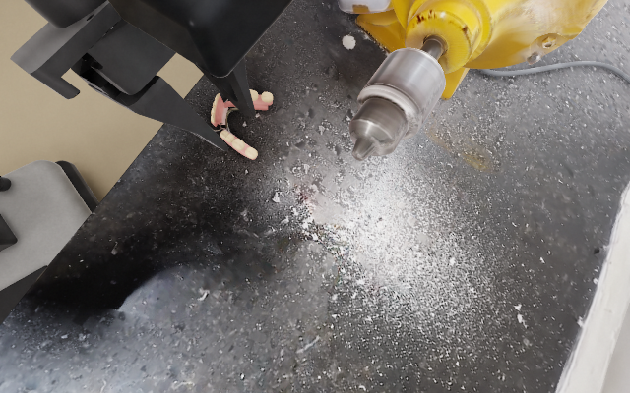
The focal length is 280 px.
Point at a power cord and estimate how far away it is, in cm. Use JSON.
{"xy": [563, 65], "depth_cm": 34.0}
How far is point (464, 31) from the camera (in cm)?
15.6
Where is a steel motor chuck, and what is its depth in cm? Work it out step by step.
Position in the image: (400, 110)
Edge pixels: (370, 78), (427, 116)
Size in pixels = sqrt((427 - 370)**2 + (116 - 78)**2) = 69 px
Physical size ~ 3.7 cm
Distance = focal length * physical size / size in pixels = 280 * 3.7 / 69 = 15.0 cm
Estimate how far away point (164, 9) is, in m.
0.065
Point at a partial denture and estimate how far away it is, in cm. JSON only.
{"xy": [220, 117], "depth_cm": 23.3}
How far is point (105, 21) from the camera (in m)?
0.109
